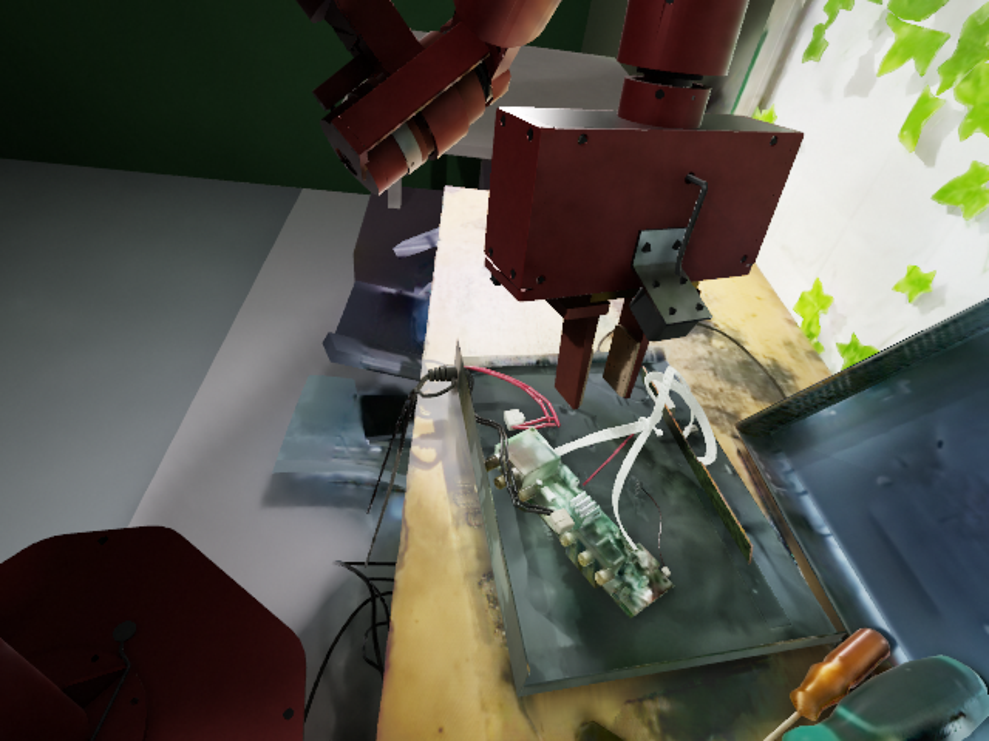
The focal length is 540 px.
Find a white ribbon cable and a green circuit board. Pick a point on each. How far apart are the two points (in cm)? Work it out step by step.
White ribbon cable: at (665, 391), depth ~ 38.5 cm
Green circuit board: at (547, 476), depth ~ 40.8 cm
Gap across the image ~ 10.4 cm
Depth gap = 40.8 - 38.5 = 2.3 cm
Straight-line distance = sqrt(gap across the image**2 + depth gap**2) = sqrt(10.4**2 + 2.3**2) = 10.7 cm
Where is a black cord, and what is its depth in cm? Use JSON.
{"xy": [452, 372], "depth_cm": 44.5}
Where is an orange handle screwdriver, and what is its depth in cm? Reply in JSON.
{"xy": [867, 656], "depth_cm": 31.3}
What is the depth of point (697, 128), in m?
0.235
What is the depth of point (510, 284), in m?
0.248
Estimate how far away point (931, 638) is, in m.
0.343
